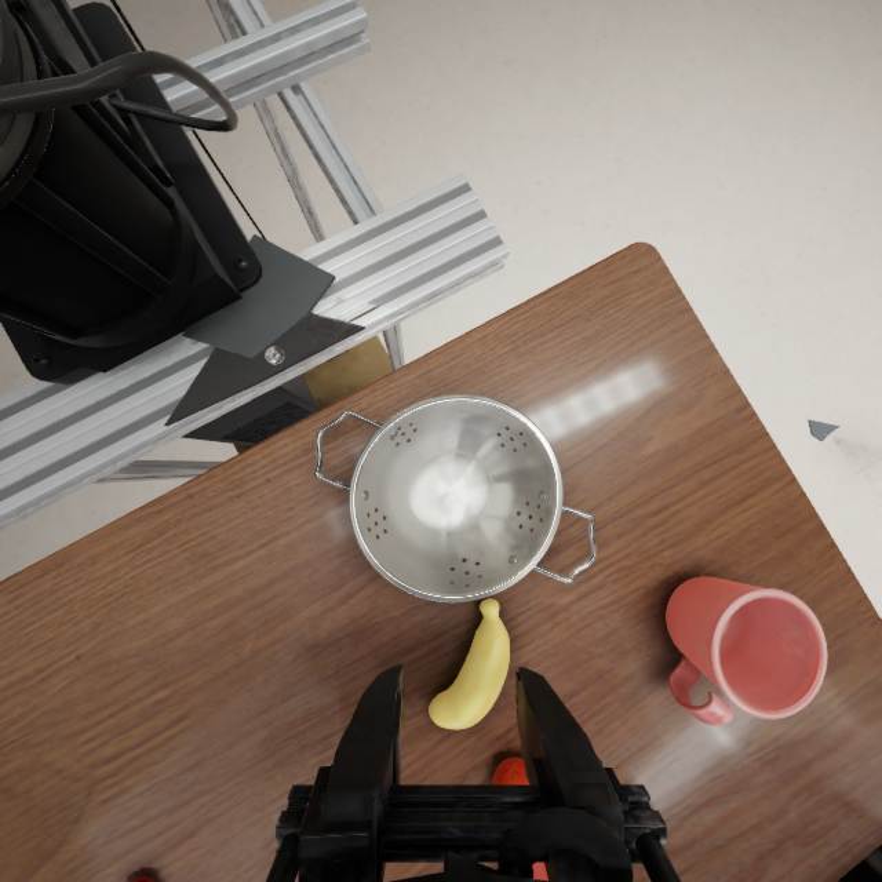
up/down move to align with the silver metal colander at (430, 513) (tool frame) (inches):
2.3 up
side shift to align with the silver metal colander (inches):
0.5 left
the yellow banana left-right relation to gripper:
right
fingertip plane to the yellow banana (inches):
1.6
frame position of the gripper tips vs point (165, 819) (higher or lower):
higher
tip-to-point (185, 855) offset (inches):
5.6 left; 4.6 down; 1.5 forward
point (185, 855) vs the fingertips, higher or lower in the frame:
lower
